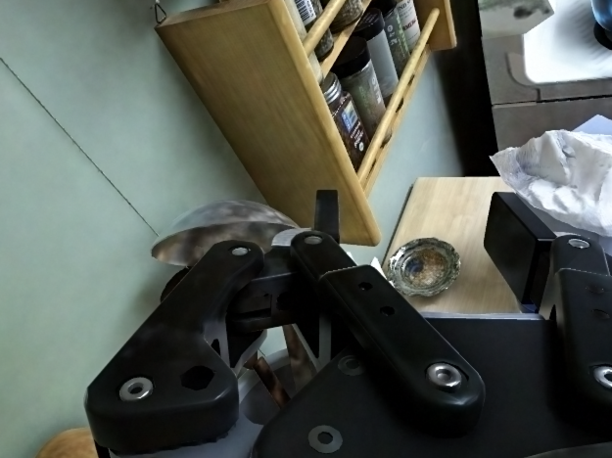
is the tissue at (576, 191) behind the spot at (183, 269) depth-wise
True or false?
True
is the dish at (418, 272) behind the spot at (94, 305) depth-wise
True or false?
True
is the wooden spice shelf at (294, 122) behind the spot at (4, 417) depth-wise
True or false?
True
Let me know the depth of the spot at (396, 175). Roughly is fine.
It's roughly 70 cm from the lens.
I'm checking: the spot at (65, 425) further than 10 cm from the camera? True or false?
True
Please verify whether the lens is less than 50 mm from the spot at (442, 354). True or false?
False
